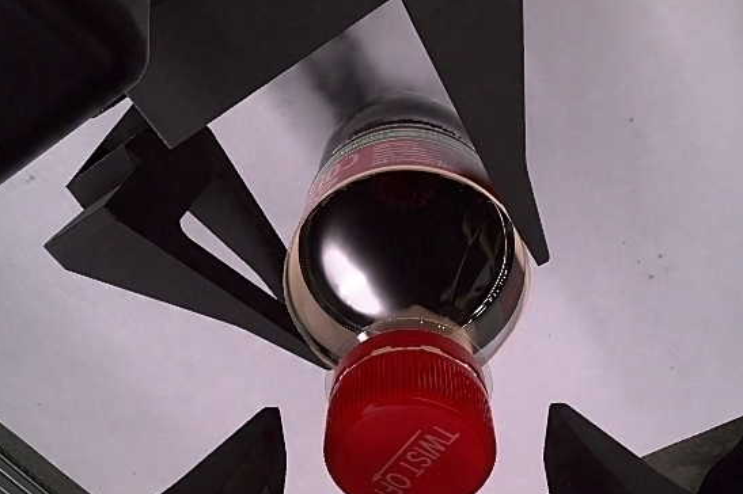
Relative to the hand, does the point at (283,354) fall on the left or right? left
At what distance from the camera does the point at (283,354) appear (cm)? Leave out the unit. 29.1
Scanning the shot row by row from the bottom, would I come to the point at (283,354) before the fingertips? no
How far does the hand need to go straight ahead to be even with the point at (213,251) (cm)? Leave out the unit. 14.9
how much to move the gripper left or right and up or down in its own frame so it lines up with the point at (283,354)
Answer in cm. 5.6 left / 8.9 down
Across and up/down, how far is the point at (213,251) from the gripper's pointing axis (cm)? 8.2 left / 3.5 down
